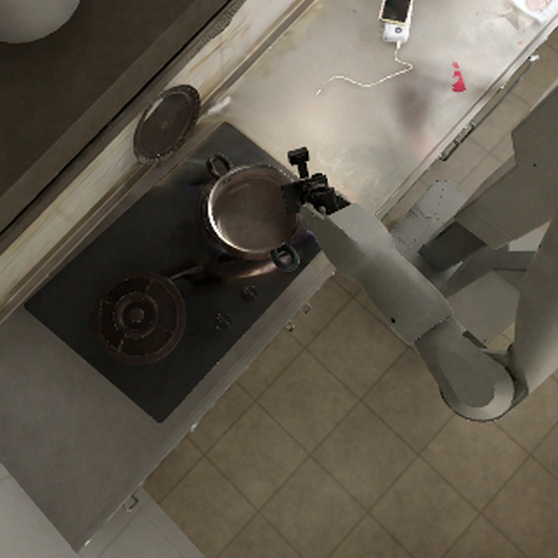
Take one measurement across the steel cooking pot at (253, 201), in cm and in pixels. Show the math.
True size ≈ 24.0 cm
Edge pixels: (253, 163), (253, 259)
Size in the image = 259 - 163 = 96 px
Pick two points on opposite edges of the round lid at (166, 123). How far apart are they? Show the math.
True size ≈ 23.6 cm
Edge pixels: (135, 155), (197, 93)
Size in the image = √((197 - 135)² + (155 - 93)²) = 88 px
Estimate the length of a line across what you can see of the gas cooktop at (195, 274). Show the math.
True size ≈ 47.5 cm
Edge pixels: (126, 211), (251, 325)
Size in the image = √((251 - 126)² + (325 - 211)²) = 169 px
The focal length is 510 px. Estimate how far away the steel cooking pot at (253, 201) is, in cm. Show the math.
Distance = focal length · true size / size in the image = 510 · 24.0 / 96 = 127.5 cm
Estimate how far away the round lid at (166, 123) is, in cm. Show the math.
Distance = focal length · true size / size in the image = 510 · 23.6 / 88 = 136.8 cm
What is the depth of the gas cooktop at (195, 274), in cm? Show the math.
Distance = focal length · true size / size in the image = 510 · 47.5 / 169 = 143.3 cm
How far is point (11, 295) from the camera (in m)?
1.359
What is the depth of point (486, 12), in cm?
150.2
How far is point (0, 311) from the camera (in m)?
1.360
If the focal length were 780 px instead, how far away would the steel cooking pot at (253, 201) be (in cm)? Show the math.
Distance = focal length · true size / size in the image = 780 · 24.0 / 96 = 195.0 cm
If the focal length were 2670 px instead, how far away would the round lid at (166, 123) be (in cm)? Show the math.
Distance = focal length · true size / size in the image = 2670 · 23.6 / 88 = 716.0 cm
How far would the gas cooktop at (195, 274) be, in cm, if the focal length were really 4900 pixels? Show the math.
Distance = focal length · true size / size in the image = 4900 · 47.5 / 169 = 1377.2 cm
